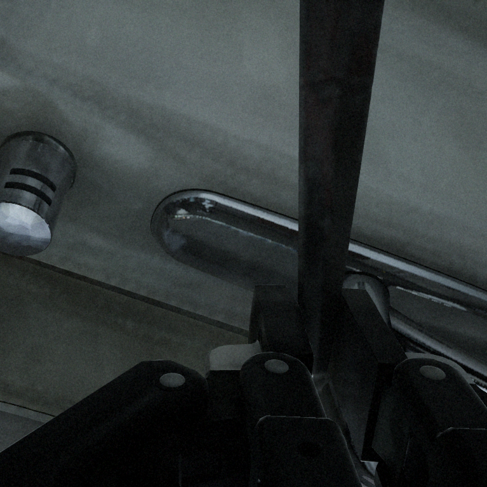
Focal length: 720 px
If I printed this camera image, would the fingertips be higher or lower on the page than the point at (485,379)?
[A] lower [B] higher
B
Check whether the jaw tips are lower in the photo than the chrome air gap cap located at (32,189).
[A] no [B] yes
B
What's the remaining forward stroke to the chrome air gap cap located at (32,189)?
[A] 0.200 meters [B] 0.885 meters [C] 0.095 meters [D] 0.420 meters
A
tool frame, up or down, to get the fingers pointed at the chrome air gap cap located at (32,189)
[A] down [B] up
A
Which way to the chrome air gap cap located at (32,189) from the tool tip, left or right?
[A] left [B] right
A
